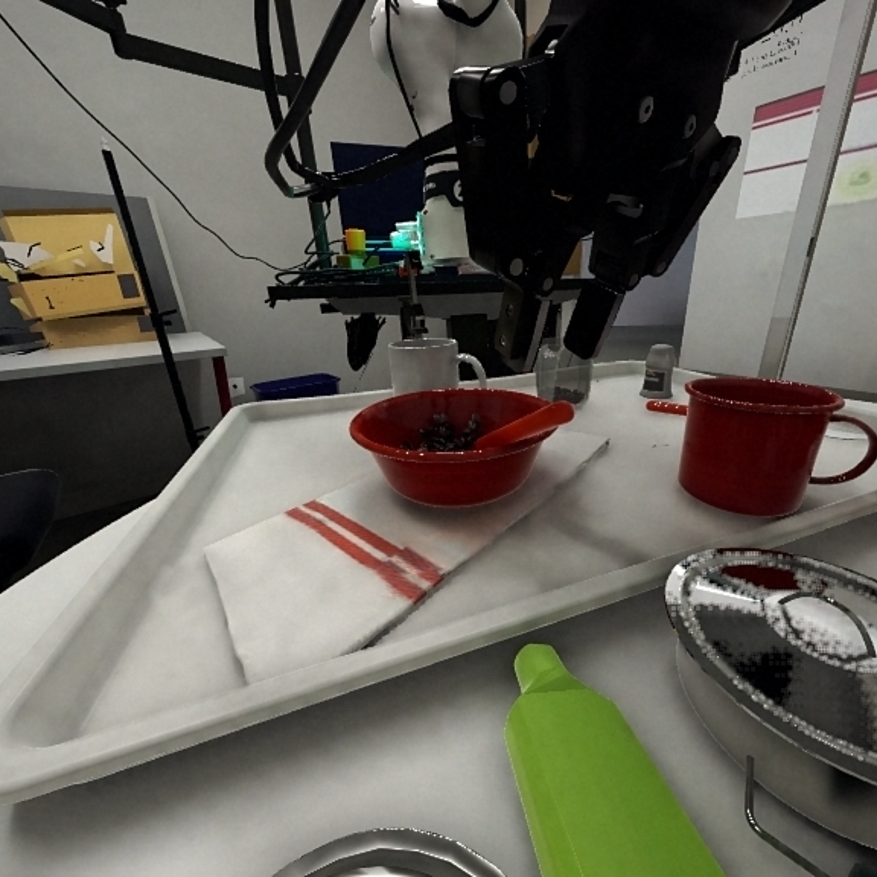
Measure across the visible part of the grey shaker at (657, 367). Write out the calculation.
Physical size ≈ 7.4 cm
Edge pixels: (655, 398), (660, 344)
Size in pixels = sqrt((660 - 655)^2 + (398 - 344)^2) = 54 px
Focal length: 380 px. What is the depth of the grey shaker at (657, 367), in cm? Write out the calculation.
Distance = focal length * physical size / size in pixels = 380 * 7.4 / 54 = 52.1 cm
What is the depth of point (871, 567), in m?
0.224
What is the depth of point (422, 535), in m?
0.252
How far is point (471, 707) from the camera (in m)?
0.157
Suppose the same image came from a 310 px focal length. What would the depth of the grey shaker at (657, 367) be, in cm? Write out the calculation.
Distance = focal length * physical size / size in pixels = 310 * 7.4 / 54 = 42.5 cm
